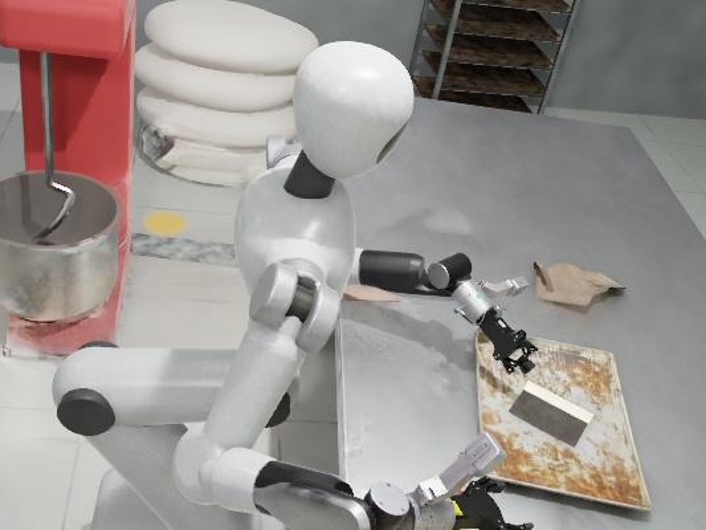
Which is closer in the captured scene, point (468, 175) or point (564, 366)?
point (564, 366)

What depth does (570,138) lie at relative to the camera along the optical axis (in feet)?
9.57

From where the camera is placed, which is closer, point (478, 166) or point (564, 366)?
point (564, 366)

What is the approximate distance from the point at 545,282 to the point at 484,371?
1.358 ft

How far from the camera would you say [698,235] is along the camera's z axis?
250.8 cm

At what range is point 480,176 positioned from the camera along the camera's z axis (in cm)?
257.2

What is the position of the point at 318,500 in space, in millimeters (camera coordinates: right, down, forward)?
(-46, 313, 1126)

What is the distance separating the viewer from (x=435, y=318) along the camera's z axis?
6.432ft

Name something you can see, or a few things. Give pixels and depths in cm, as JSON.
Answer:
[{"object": "bench scraper", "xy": [545, 408], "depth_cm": 176.4}]

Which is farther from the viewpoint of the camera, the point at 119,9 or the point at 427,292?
the point at 119,9

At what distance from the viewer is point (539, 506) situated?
155.6 cm

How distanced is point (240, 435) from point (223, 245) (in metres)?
2.21

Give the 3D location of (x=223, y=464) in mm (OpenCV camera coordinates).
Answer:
(-195, 300, 1272)

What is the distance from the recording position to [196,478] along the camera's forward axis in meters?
1.31

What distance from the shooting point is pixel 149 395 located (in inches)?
64.11

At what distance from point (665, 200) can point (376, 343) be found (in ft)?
4.19

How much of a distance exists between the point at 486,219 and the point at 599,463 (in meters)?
0.88

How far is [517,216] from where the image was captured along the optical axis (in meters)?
2.41
